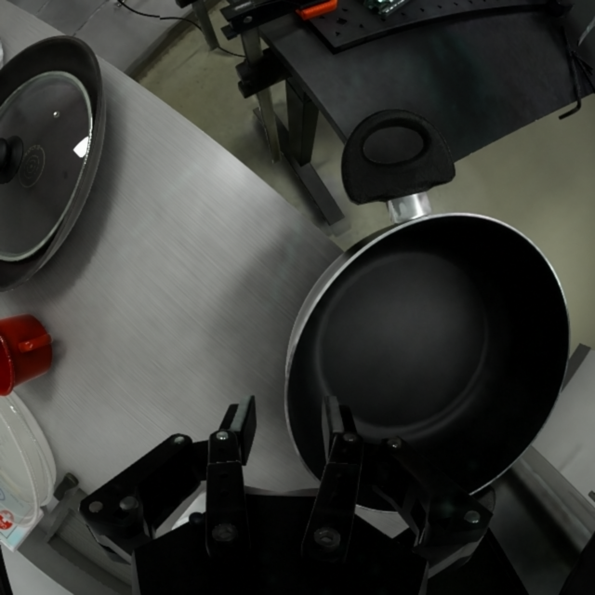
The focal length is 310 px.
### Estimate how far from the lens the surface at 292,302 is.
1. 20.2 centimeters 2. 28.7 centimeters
2

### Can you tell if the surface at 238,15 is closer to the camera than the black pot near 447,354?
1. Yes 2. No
1

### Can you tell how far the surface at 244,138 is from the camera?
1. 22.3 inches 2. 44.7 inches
2

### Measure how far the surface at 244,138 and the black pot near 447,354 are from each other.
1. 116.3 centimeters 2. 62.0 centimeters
1

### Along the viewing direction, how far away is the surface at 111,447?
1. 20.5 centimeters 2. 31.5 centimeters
2

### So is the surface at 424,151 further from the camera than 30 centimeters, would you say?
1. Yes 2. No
2

